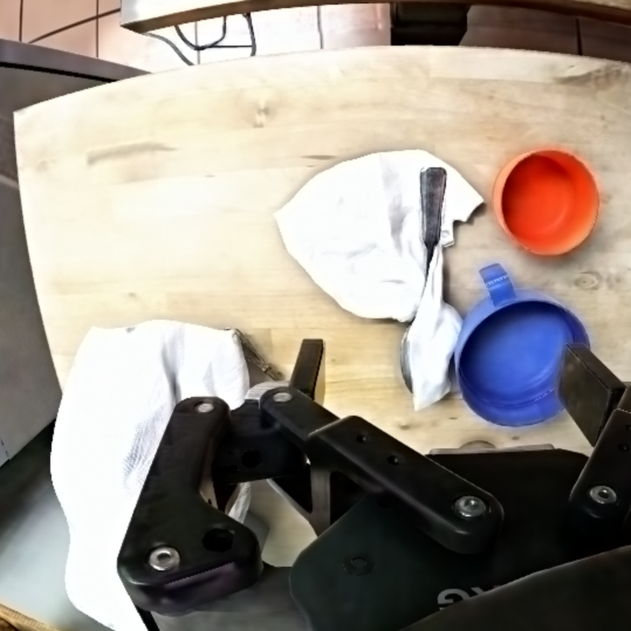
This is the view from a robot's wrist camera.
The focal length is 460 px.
How far from the camera would you say the metal spoon at pixel [432, 231] is? Tell me briefly.
Answer:
It's about 33.8 cm away.
Where along the depth axis is the orange bowl at pixel [549, 217], counting from the camera? Tell me briefly.
Answer:
32.0 cm from the camera.
Distance from the metal spoon at pixel [432, 231] to the white napkin at pixel [375, 206]? Tell me briefly.
Answer:
Roughly 4.7 cm.
depth from camera for the blue bowl at pixel [527, 365]
Tell me briefly.
Answer:
Close to 36.4 cm.
Please give distance of pixel [330, 321] from the blue bowl at pixel [527, 365]. Tell me briefly.
Answer:
Estimated: 17.3 cm.
